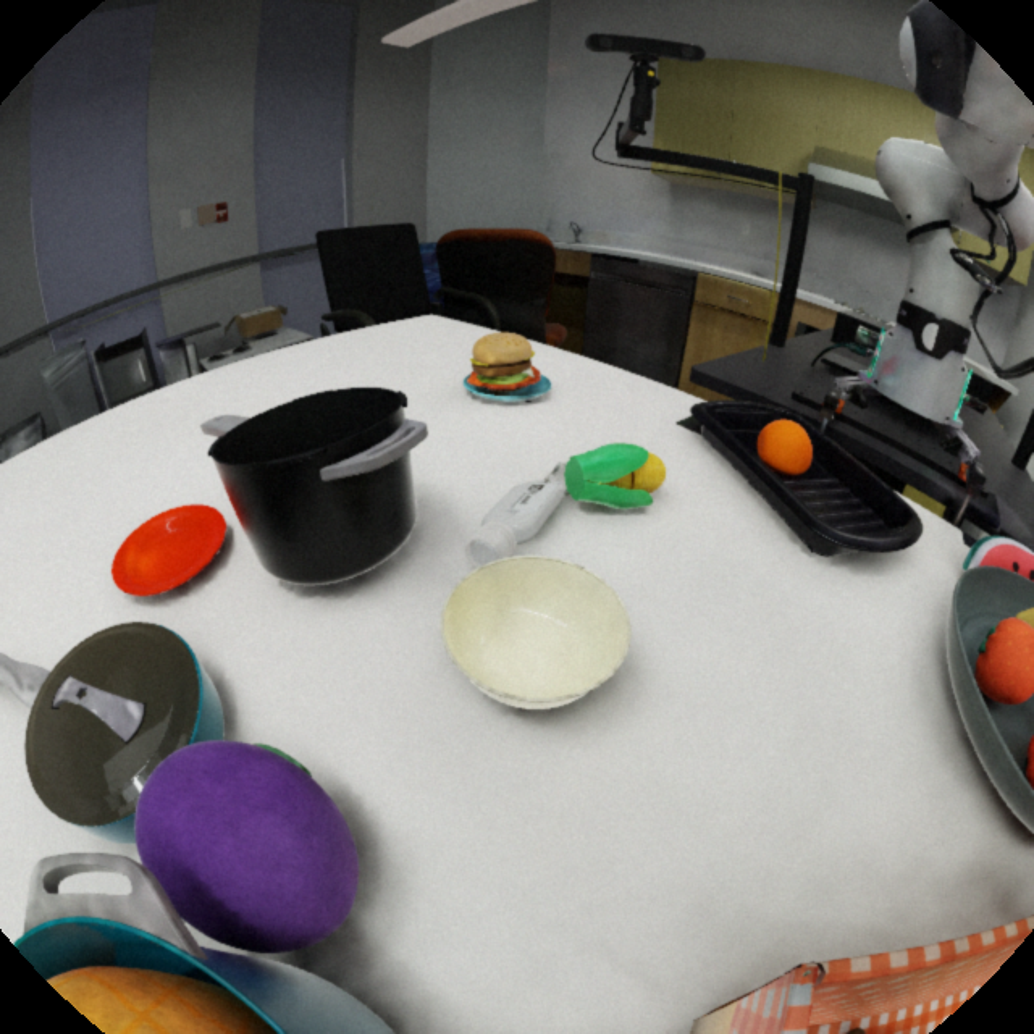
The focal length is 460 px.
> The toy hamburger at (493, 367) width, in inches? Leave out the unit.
2.5
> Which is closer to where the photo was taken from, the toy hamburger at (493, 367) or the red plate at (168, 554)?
red plate
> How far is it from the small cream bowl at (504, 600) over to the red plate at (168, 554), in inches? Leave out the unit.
9.5
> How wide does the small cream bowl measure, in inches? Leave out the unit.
3.1
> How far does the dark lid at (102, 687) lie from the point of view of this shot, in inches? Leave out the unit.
5.3
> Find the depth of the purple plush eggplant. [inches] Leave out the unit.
3.1
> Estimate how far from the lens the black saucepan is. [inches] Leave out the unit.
7.7
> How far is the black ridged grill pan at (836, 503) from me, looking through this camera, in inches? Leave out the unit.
13.6
